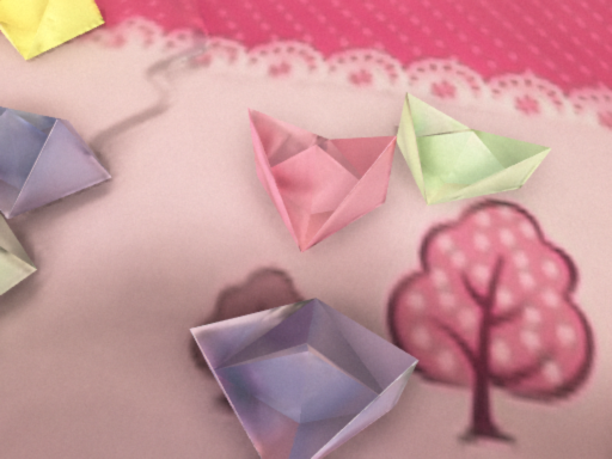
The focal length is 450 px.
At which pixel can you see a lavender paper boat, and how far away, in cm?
(316, 393), 11.5 cm

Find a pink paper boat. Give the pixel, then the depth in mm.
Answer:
[341, 177], 154 mm

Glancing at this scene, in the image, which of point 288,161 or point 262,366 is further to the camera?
point 288,161

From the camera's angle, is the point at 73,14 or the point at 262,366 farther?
the point at 73,14

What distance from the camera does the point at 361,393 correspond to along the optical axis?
11.9 centimetres

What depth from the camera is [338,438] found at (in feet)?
0.36

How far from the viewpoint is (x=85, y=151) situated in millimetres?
148

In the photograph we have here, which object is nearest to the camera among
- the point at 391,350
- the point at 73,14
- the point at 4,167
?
the point at 391,350

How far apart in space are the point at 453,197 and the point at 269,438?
4.12 inches

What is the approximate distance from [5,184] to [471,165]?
169mm

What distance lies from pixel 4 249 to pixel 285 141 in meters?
0.10

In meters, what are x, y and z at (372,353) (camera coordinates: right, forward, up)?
(0.018, 0.121, -0.034)

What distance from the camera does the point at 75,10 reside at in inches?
7.91

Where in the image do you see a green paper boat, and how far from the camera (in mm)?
[445, 157], 171 mm

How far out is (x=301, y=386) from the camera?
0.11 meters

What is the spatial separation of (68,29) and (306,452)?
203 mm

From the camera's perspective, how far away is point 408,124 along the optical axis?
0.551ft

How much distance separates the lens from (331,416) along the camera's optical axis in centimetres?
12.1

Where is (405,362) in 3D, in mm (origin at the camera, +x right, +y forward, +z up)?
(24, 106, -32)

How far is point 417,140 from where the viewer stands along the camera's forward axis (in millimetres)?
178
